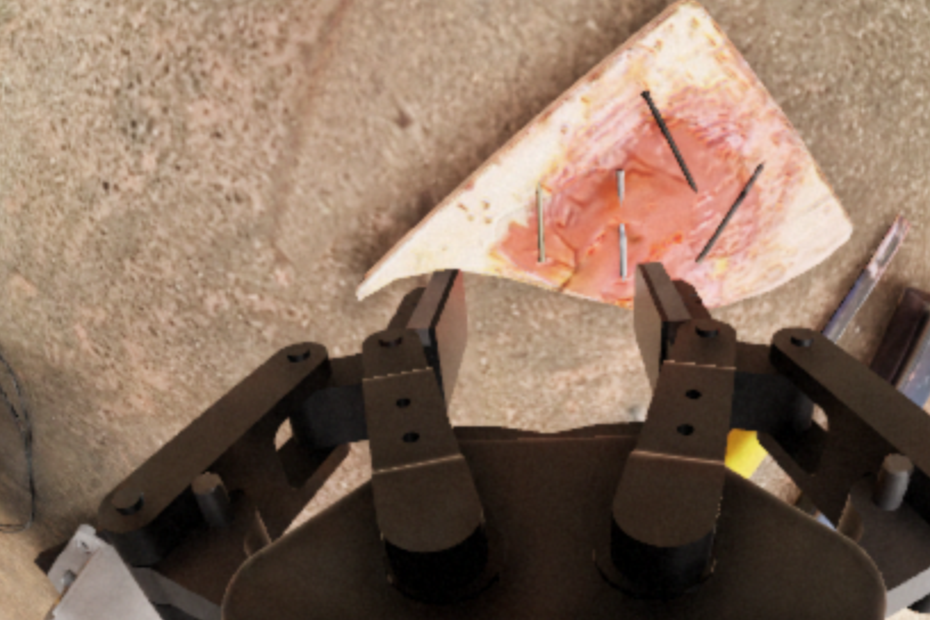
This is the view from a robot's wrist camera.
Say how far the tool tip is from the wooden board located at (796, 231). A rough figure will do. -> I'd put it at 6 inches.
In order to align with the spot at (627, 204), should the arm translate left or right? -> Looks like right.
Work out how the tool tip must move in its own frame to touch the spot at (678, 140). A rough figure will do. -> Travel 2 inches to the right, 1 inch up and 4 inches forward.
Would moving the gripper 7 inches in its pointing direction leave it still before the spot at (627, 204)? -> nope
